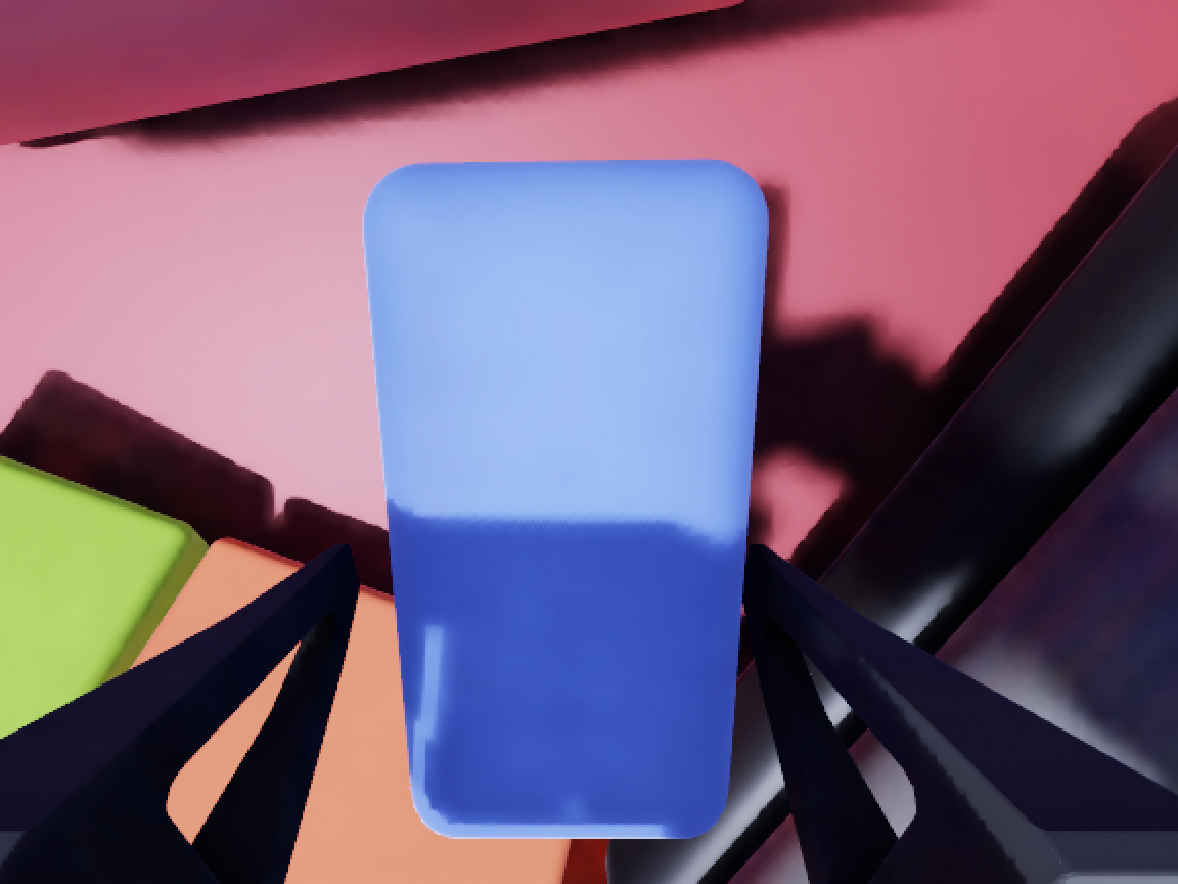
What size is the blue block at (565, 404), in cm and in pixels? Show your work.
True span ≈ 13.9 cm
Endpoints: (565, 159), (565, 838)
Span in pixels = 838 − 159 = 679 px
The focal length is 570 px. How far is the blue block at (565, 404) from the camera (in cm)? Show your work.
Distance from the camera = focal length × true span ÷ span in pixels = 570 × 13.9 ÷ 679 = 11.7 cm
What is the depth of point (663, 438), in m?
0.106
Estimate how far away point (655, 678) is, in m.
0.118
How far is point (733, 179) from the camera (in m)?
0.098
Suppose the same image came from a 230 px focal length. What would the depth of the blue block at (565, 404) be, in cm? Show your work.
Distance from the camera = focal length × true span ÷ span in pixels = 230 × 13.9 ÷ 679 = 4.7 cm
